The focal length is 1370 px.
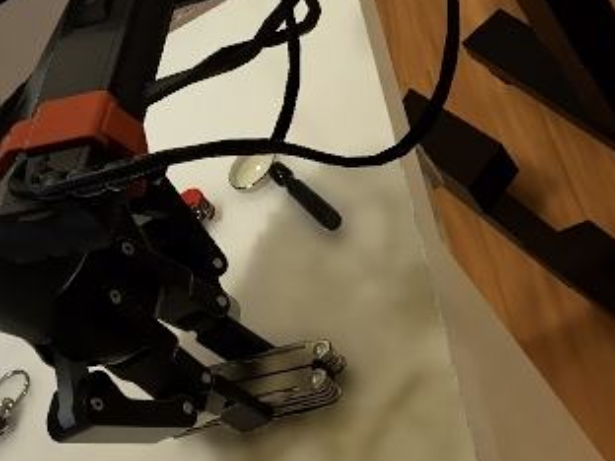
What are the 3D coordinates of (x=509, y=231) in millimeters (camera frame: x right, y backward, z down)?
(231, -1558, 1)

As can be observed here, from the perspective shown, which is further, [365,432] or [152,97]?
[365,432]

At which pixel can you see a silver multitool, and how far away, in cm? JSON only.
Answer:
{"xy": [273, 373], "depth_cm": 62.2}

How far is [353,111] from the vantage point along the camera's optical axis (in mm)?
740

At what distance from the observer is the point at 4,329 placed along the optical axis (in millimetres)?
553

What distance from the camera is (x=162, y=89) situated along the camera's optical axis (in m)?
0.497

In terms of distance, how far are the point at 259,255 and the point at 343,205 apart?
2.02 inches

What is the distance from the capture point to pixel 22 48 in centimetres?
225.9

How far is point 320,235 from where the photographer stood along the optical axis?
0.690 meters

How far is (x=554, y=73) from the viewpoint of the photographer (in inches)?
65.08

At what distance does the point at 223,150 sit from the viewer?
43.4 cm

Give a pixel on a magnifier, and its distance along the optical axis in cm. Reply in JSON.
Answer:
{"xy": [257, 176], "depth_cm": 73.8}

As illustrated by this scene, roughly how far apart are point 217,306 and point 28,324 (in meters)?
0.098

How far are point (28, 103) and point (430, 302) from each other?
0.680ft

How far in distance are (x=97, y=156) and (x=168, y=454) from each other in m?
0.222

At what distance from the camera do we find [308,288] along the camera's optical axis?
670 millimetres

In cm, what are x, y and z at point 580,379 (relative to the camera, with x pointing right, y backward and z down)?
(29.3, -146.5, 16.0)
